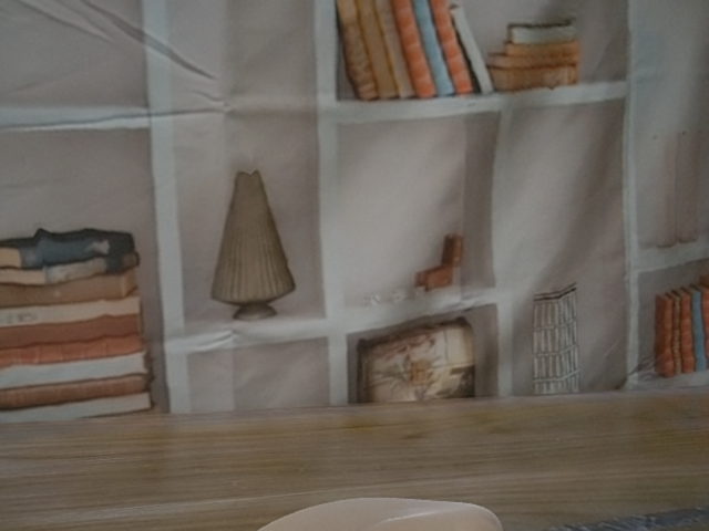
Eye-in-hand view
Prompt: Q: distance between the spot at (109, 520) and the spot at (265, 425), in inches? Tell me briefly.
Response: Approximately 7.5 inches.

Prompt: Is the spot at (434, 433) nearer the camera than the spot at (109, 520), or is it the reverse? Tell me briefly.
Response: That would be the spot at (109, 520).

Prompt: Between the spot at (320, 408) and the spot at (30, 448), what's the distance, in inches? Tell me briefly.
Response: Around 10.0 inches, point to point.

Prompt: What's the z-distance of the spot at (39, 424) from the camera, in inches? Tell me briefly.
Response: Around 22.6 inches.

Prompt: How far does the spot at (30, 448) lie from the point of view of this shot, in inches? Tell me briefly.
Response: About 20.7 inches.

